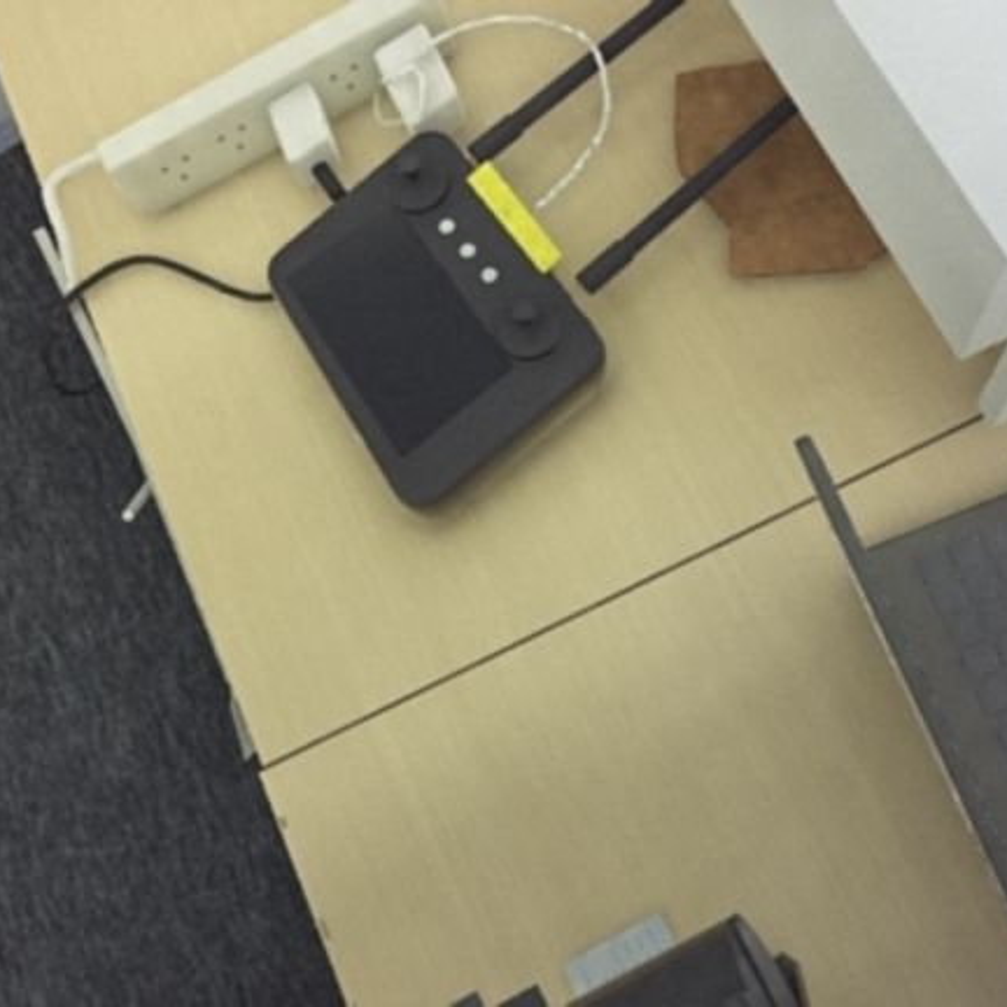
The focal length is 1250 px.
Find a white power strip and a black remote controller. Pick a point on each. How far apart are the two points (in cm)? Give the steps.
White power strip: at (306, 87), depth ≈ 73.4 cm
Black remote controller: at (439, 252), depth ≈ 69.7 cm
Gap across the image ≈ 13.3 cm
Depth gap = 73.4 − 69.7 = 3.7 cm
Distance = √(gap across the image² + depth gap²) = √(13.3² + 3.7²) = 13.8 cm
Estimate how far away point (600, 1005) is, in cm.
37.4
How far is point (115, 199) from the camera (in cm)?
77.6
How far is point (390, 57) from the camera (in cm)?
73.2
